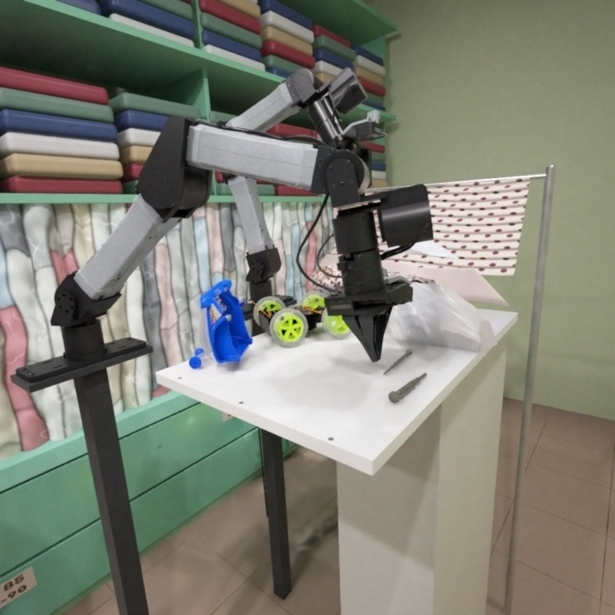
How far from the camera would you say the blue shell at pixel [230, 330] is (millimeters)? Reply in plain English.
Answer:
661 millimetres.
How far from the camera would you say the surface at [27, 166] is (millimeters)? Reply in plain English.
Answer:
1058 millimetres.
How far from the camera would you say the white plastic bag at pixel [439, 324] is (millimeters)? Reply in plain English.
Answer:
670 millimetres.
How far from the camera would you say the surface at [372, 209] is (millimeters)? Reply in plain English.
Answer:
489 millimetres.
How far from the camera would you say the surface at [456, 461] is (millimeters)? Reply in plain English.
Answer:
674 millimetres.
How far from the camera would you say the surface at [128, 261] is (millimeters)? Reply in plain English.
Answer:
600 millimetres.
What distance separates the surface at [126, 278] from the camera (millimeters)? Reply in plain English.
Answer:
Close to 640 millimetres.
